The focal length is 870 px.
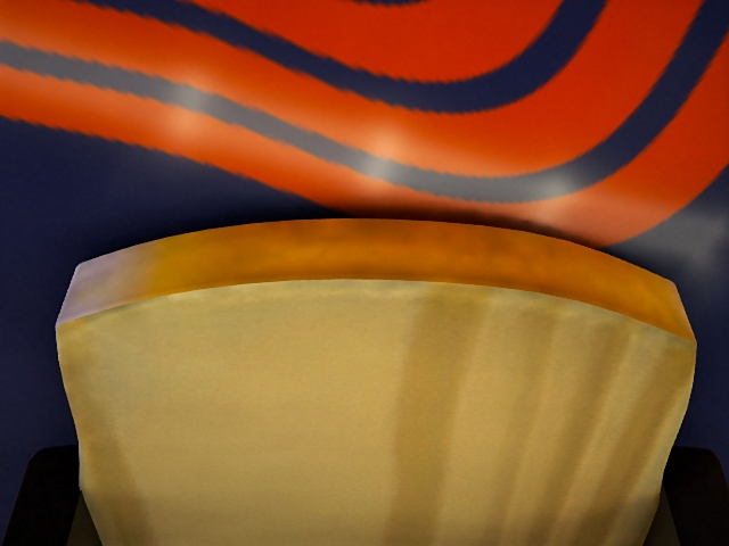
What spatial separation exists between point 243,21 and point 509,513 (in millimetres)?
59

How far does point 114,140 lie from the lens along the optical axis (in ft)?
0.253

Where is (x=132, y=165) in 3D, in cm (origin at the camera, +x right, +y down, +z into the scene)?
(-2.1, -1.0, 7.9)

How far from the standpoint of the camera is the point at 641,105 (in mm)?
74

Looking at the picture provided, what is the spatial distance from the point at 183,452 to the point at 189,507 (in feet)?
0.034

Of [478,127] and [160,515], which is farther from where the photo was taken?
[160,515]

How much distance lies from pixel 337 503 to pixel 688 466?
0.038 metres

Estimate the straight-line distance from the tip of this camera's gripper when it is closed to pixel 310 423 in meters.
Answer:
0.026

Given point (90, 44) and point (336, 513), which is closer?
point (90, 44)

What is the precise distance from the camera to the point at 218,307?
0.240ft

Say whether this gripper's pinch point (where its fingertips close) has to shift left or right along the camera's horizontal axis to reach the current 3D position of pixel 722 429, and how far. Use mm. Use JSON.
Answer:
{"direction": "right", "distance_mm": 43}

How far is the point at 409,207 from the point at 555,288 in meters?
0.017

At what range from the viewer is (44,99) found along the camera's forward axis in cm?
7.4

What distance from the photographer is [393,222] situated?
7.6 cm

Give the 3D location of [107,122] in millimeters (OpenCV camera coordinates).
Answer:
(-22, -13, 76)

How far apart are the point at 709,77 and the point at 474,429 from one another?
0.126ft

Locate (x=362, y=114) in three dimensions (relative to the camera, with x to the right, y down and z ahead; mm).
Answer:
(0, -14, 75)

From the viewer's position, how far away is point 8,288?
91mm

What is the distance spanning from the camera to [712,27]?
69mm

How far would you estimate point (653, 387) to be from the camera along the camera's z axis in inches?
3.16

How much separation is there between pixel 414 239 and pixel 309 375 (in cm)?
1.6

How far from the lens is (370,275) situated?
0.071 meters

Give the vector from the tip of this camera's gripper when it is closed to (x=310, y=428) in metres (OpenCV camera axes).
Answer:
(-0.006, -0.006, -0.024)
